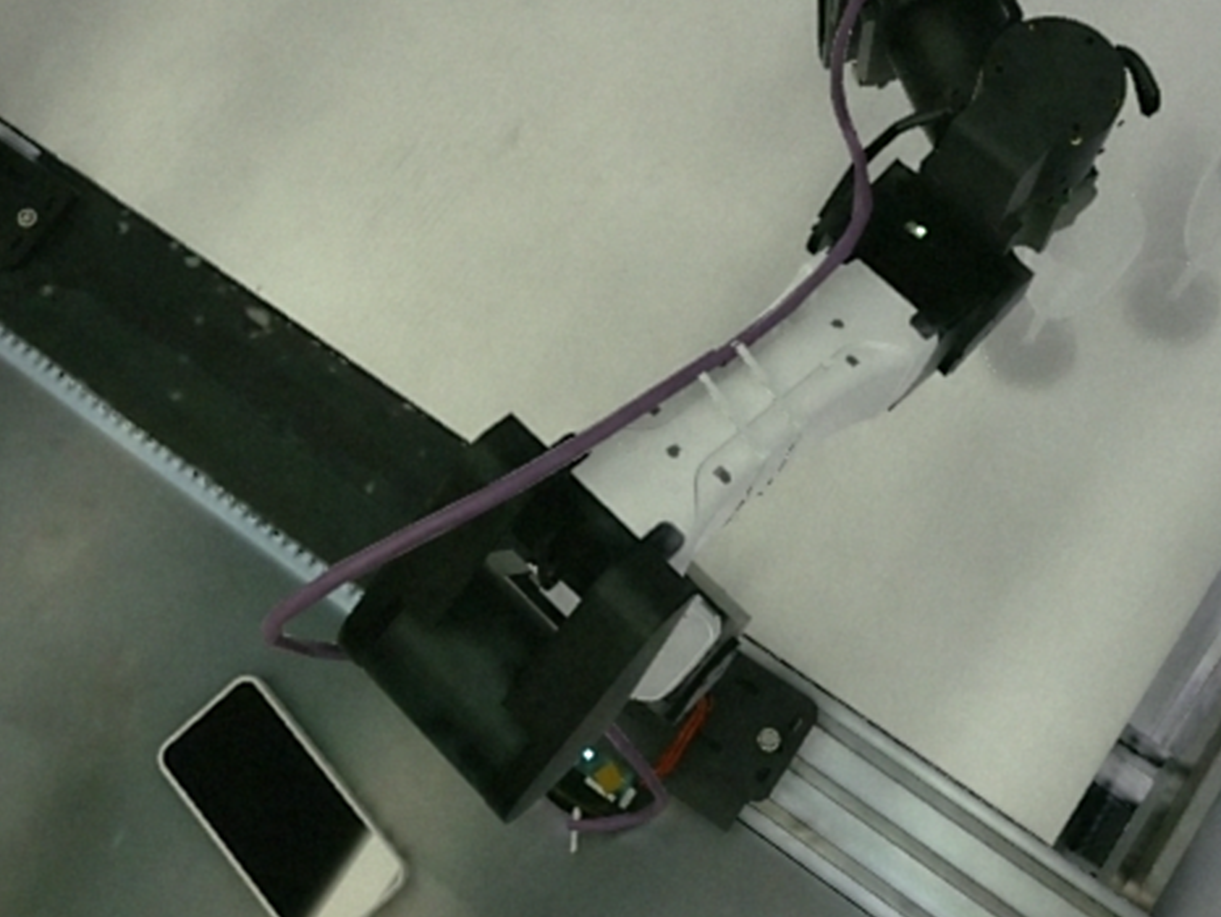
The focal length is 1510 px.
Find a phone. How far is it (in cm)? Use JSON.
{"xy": [273, 818], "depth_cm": 90.4}
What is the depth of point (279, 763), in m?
0.913
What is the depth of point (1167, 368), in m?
0.950
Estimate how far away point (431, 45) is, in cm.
106.1
